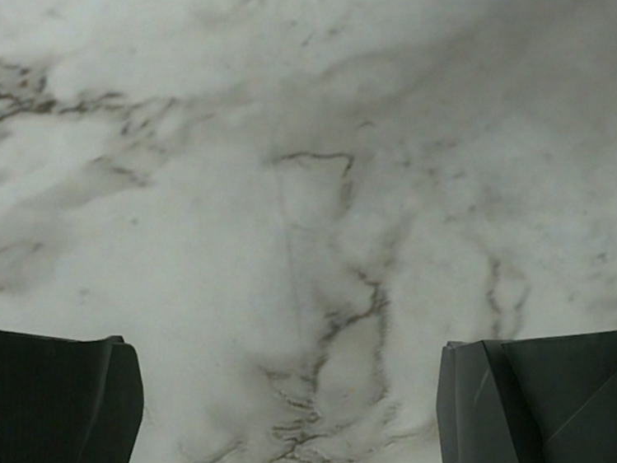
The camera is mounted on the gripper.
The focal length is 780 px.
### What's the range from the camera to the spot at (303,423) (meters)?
0.163

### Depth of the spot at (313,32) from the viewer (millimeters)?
151

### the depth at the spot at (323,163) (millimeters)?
155

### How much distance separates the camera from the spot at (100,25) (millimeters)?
155

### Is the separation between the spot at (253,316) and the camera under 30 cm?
yes

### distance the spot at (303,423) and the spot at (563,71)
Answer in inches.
3.5

